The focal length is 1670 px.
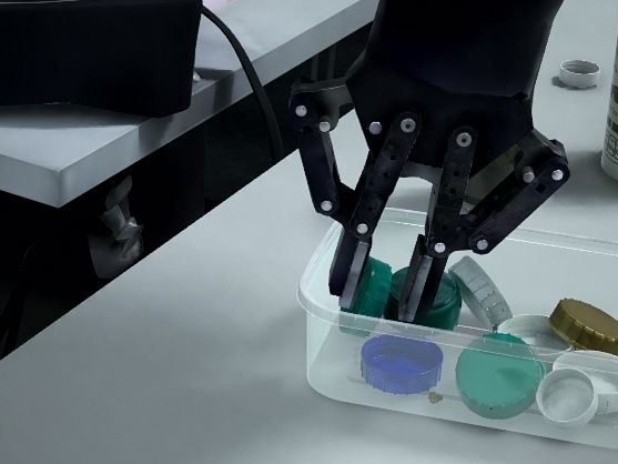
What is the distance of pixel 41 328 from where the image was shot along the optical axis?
137.4 centimetres

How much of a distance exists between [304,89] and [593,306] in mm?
206

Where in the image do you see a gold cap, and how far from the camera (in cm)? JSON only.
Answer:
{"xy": [584, 328], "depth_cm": 81.3}

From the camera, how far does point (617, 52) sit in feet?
3.290

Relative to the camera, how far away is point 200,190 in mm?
1336

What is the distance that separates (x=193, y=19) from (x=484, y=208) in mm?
308

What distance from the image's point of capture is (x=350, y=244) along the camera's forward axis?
77.1 centimetres

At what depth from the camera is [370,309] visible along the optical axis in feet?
2.681

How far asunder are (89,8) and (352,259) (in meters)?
0.305

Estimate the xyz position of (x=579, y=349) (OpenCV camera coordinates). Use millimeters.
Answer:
(132, 57, 815)

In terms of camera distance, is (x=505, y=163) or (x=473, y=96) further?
(x=505, y=163)

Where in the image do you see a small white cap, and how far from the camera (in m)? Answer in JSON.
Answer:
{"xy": [574, 76], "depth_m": 1.154}

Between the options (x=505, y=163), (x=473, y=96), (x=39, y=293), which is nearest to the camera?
(x=473, y=96)

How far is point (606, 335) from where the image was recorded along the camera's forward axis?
81.4cm

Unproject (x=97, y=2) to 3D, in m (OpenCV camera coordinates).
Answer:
(-0.127, -0.137, 1.002)

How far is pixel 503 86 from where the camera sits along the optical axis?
0.710 m

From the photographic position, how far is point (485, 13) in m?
0.687

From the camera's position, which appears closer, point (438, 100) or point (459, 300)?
point (438, 100)

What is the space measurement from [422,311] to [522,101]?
0.115 metres
